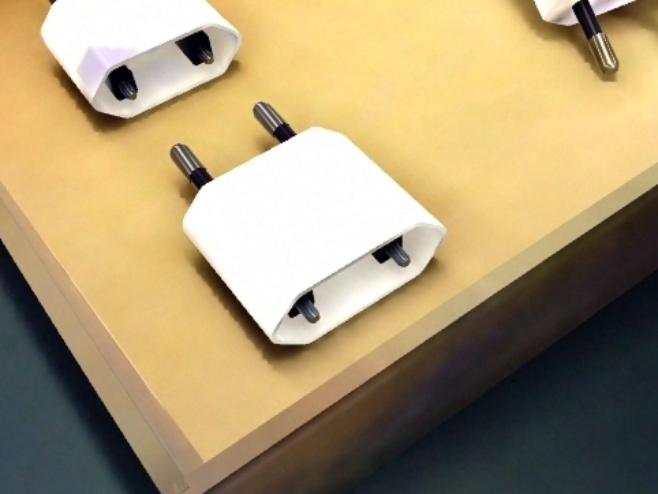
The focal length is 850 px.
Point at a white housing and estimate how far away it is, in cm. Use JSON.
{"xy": [279, 246], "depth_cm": 13.7}
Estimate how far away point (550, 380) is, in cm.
13.8
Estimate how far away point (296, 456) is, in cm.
10.8
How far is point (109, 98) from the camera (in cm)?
18.4
